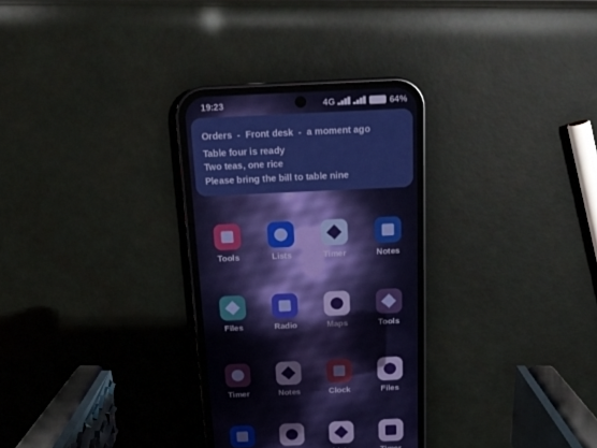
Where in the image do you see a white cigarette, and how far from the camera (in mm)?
(581,136), 216 mm

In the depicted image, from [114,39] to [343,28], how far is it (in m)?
0.070

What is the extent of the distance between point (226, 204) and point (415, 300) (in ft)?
0.225

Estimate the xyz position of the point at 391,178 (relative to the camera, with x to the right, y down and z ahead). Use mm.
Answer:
(29, -14, 217)

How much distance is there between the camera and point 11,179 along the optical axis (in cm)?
22.6

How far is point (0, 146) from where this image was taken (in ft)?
0.733

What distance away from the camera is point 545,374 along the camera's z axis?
0.159 meters

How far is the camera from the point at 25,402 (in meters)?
0.245

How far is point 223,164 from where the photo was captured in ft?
0.709

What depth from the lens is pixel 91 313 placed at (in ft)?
0.777

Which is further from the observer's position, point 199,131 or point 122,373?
point 122,373

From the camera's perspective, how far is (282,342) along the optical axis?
0.754 feet

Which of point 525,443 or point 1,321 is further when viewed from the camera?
point 1,321

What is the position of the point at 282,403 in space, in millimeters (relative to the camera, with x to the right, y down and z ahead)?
(-5, 61, 235)

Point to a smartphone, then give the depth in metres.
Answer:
(331, 211), 0.220 metres

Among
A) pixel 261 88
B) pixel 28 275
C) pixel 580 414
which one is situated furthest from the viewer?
pixel 28 275

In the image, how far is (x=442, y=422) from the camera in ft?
0.810

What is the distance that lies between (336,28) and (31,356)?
0.493ft

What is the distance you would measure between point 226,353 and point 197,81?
0.089 metres
